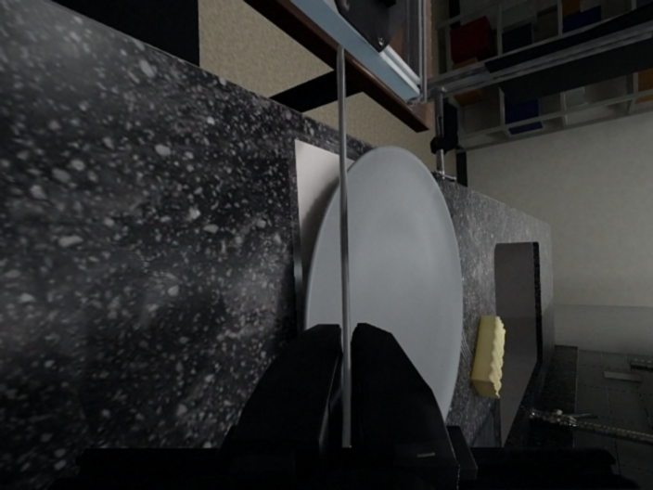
1. The yellow sponge relative to the end effector axis, up/down, as seen from the wrist camera?
20.7 cm down
2. To grab the yellow sponge, do I steer left or right?
right
